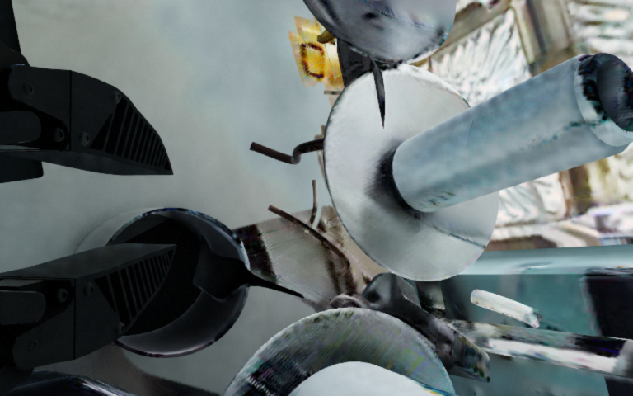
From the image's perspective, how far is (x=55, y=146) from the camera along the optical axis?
4.57 inches

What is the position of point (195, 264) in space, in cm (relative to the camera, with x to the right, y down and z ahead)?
(-8.3, 4.6, 29.6)

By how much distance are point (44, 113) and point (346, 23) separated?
0.563 ft

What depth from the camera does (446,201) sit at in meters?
0.209

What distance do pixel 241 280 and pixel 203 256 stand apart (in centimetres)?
5.9

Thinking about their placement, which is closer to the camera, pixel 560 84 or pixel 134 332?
pixel 560 84

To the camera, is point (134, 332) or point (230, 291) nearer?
point (230, 291)

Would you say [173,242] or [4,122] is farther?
[173,242]

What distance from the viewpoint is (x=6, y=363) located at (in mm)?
98

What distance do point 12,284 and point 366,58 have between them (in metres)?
0.195

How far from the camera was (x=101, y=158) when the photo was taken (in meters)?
0.136

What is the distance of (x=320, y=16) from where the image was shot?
22.8 centimetres

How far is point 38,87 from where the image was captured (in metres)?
0.106

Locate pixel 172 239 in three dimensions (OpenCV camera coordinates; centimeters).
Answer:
(-9.7, 2.8, 29.1)

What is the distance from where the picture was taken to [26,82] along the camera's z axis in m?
0.102

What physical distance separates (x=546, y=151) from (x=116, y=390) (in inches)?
7.14

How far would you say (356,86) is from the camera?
9.06 inches
